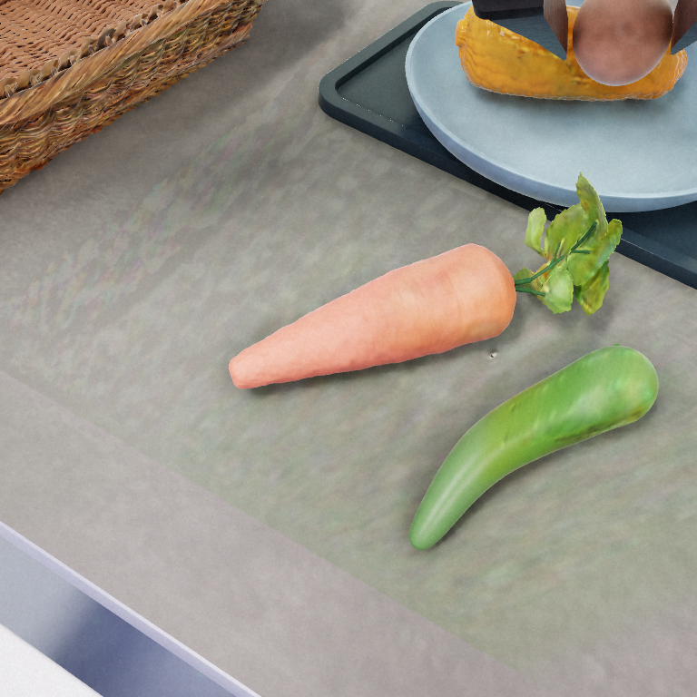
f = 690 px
> camera to the carrot located at 452,308 distance pls
Round it.
The depth is 29 cm.
> How far back from the lens is point 396,474? Round it.
I'd say 28 cm.
> From this vantage point, how far off is the green vegetable located at 613,377? Round it.
27 cm.
> From the camera, how far is point 342,546? Round it.
The camera is 26 cm from point 342,546.
> What's nearer the camera in this picture, point 56,325 or point 581,610?
Point 581,610, by the look of it.
> I need the depth offset of point 516,237 relative to point 75,418, please. Round it.
The gap is 8 cm.
